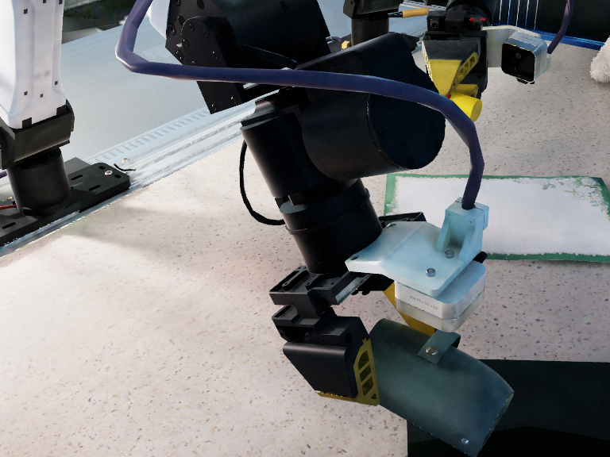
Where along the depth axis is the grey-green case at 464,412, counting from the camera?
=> 0.449m
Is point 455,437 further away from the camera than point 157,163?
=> No
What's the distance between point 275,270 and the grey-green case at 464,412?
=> 0.291m
